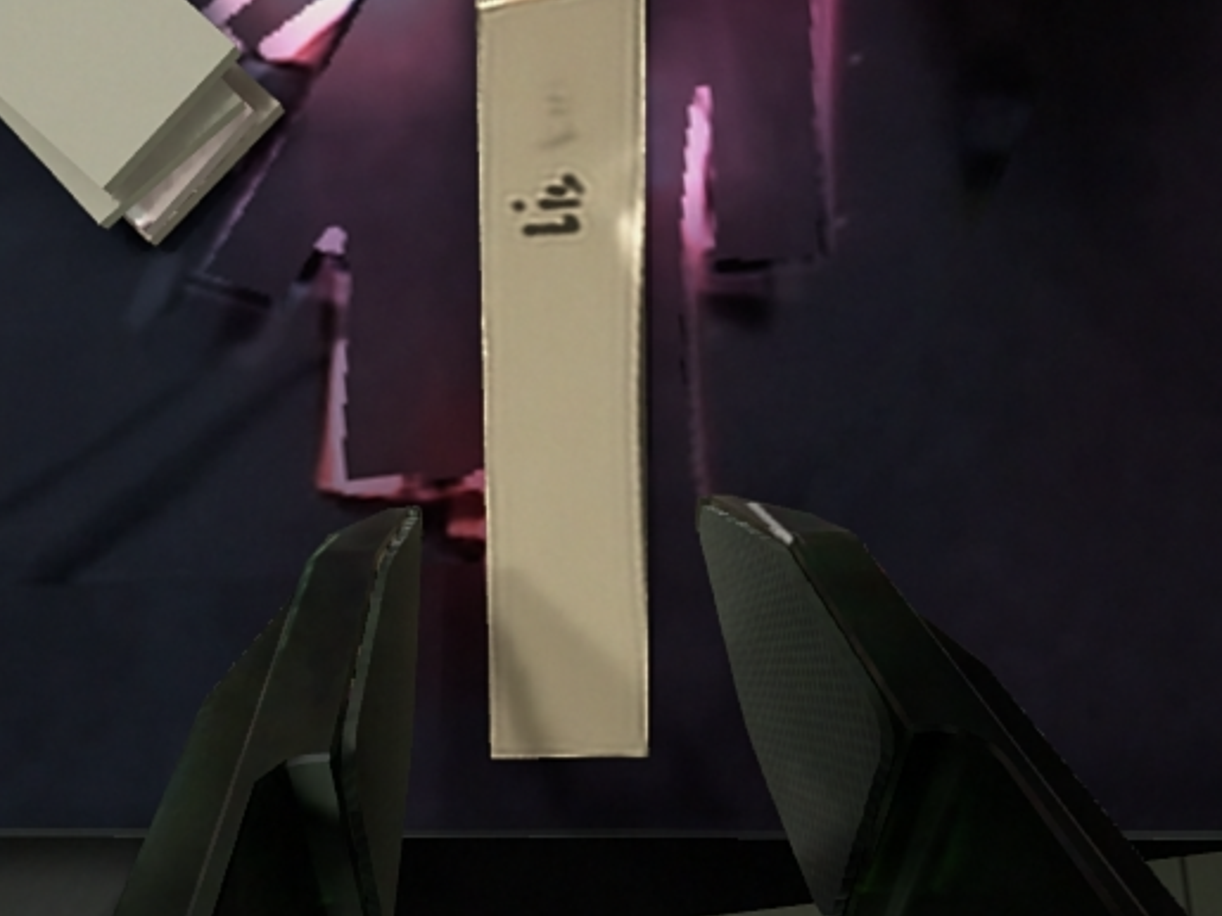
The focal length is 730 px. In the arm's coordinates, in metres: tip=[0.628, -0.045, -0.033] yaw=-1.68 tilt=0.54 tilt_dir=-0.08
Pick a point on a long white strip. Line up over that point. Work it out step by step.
Long white strip: at (145, 217)
Going straight down, the gripper lands at: (555, 517)
Offset right in the picture ~ -0.069 m
Offset up in the picture ~ 0.051 m
Picture right, in the arm's axes = (cos(yaw), sin(yaw)) = (cos(-1.68), sin(-1.68)) = (-0.109, -0.994)
Picture up, in the arm's axes = (-sin(yaw), cos(yaw)) = (0.994, -0.109)
Move = offset right * picture right + offset up * picture up = -0.069 * (-0.109, -0.994) + 0.051 * (0.994, -0.109) = (0.058, 0.063) m
New position = tip + move = (0.628, -0.045) + (0.058, 0.063) = (0.686, 0.018) m
Distance to move = sqrt(0.058**2 + 0.063**2) = 0.086 m
Lined up before the move (within 0.02 m)? 0.086 >= 0.02, so no
